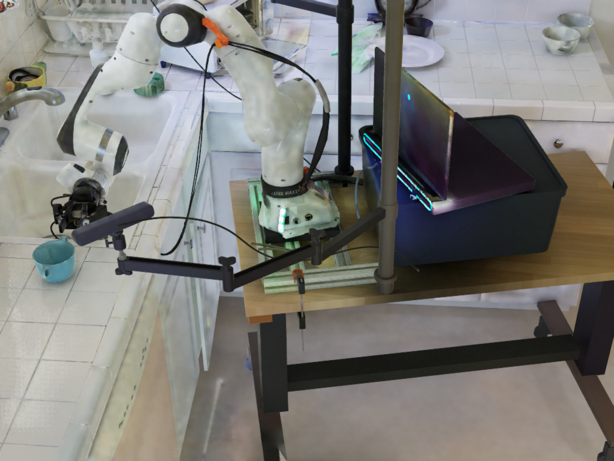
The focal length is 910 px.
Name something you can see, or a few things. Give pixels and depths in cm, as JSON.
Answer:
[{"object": "cabinet door", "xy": [212, 286], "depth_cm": 315.2}, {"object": "laptop", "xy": [441, 163], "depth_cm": 222.1}, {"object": "blue cup", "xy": [56, 266], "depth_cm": 210.1}]

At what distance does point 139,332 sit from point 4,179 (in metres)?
0.760

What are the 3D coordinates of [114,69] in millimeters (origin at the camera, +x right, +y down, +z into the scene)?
(-482, -402, 2283)

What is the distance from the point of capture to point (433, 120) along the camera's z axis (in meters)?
2.202

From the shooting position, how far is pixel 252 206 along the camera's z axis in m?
2.609

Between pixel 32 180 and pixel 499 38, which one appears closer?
pixel 32 180

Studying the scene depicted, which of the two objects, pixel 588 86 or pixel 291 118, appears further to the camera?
pixel 588 86

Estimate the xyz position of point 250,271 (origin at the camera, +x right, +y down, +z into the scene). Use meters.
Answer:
(-0.120, 0.087, 1.953)

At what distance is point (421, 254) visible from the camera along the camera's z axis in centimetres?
241.9

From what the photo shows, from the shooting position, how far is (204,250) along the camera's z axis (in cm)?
293.5

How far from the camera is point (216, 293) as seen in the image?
329.4 cm

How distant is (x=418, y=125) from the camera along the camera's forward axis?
7.487 feet

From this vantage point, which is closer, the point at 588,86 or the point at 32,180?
the point at 32,180

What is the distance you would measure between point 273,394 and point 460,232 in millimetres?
842

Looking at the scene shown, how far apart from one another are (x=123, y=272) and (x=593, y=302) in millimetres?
1565

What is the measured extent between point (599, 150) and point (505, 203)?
732mm

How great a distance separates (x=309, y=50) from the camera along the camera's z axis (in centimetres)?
317.3

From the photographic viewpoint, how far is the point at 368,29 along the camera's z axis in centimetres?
325.2
